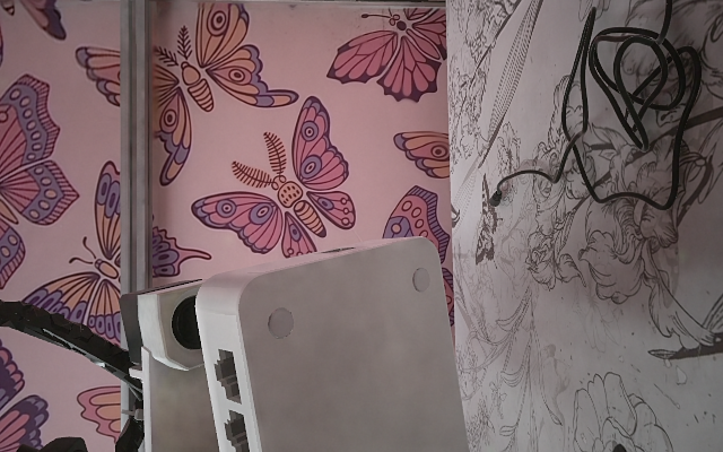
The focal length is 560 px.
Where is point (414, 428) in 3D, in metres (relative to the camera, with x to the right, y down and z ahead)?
(0.014, 0.055, 0.151)

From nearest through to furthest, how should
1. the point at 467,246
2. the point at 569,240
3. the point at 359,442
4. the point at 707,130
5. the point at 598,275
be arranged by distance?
1. the point at 359,442
2. the point at 707,130
3. the point at 598,275
4. the point at 569,240
5. the point at 467,246

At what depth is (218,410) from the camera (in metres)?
0.13

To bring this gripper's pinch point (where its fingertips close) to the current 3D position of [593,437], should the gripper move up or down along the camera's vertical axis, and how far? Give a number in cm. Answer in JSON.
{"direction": "down", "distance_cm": 7.6}

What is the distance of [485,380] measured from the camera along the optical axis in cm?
53.1

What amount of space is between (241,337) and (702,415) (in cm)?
20.2

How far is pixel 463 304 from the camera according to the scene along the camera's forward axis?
0.61m

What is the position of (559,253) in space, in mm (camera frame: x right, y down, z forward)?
(127, 18, 360)

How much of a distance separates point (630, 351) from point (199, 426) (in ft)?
0.68

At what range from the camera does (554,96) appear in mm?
364

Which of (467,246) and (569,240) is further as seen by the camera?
(467,246)

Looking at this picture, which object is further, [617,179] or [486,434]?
[486,434]

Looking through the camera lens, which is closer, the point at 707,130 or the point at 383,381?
the point at 383,381

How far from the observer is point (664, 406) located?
25.2 cm

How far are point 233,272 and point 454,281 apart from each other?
20.95 inches

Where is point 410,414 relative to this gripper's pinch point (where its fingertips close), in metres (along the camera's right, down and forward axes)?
(0.016, 0.006, 0.050)

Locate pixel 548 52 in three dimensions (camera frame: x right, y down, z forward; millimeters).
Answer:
(124, -115, 372)

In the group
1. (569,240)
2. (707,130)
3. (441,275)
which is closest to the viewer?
(441,275)

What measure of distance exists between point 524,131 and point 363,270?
0.31m

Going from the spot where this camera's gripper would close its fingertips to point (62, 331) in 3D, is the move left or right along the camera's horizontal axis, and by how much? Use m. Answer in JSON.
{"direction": "left", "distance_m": 0.122}

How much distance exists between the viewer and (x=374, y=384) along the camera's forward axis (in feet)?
0.47

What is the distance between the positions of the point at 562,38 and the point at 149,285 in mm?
551

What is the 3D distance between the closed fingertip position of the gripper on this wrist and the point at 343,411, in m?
0.04

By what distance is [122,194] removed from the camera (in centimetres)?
67.6

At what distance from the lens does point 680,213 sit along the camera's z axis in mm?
239

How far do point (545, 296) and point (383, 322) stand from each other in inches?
10.53

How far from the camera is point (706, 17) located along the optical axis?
221 millimetres
